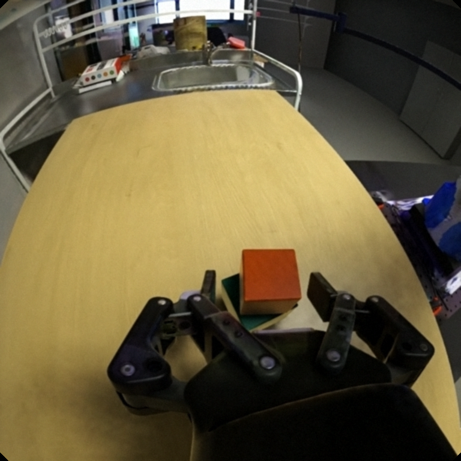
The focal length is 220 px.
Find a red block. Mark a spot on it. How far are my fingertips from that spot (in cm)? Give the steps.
Where the fingertips would meet: pixel (262, 278), depth ≈ 16.9 cm
Red block: pixel (281, 289), depth ≈ 13.9 cm
Ahead = object depth - fingertip depth = 13.9 - 16.9 = -3.0 cm
Right of the fingertips ≈ 0.8 cm
Down from the fingertips ≈ 0.1 cm
Distance = sqrt(ahead^2 + right^2 + down^2) = sqrt((-3.0)^2 + 0.8^2 + 0.1^2) = 3.1 cm
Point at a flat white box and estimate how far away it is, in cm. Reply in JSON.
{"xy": [96, 85], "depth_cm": 70.3}
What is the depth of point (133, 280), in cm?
23.2
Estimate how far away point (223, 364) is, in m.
0.07
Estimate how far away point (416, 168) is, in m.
0.55
